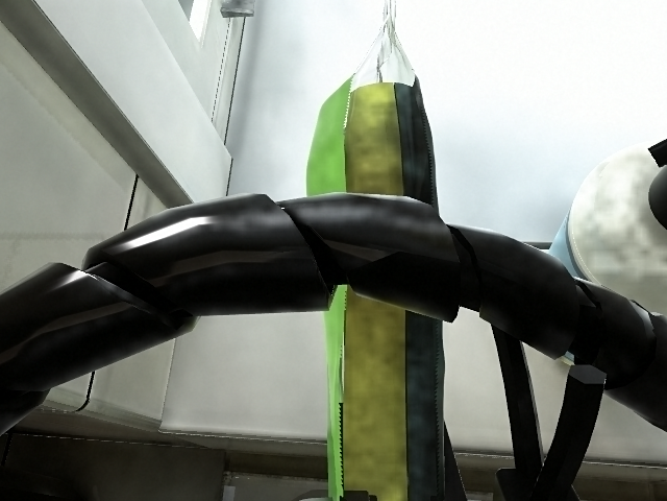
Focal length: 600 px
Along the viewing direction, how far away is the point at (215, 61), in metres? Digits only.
0.37
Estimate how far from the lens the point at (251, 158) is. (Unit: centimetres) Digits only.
38
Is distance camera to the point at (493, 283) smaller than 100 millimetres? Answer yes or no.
Yes.
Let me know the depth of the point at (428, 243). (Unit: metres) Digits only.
0.06
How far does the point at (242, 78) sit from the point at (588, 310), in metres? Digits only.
0.37
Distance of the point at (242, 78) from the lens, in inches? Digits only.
16
